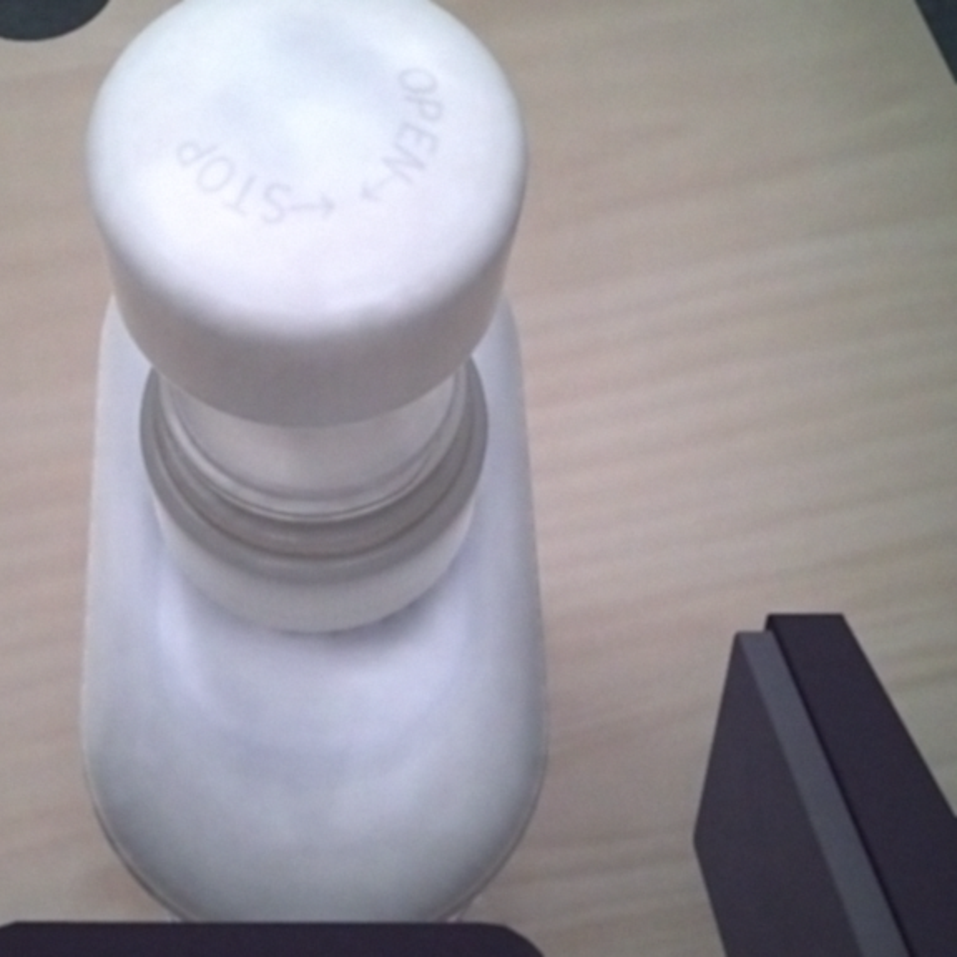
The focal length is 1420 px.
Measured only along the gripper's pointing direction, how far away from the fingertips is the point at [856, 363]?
That'd be 22.8 cm.
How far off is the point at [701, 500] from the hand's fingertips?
Close to 24.3 cm.
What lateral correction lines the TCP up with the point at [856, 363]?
Should be 14.2 cm right.
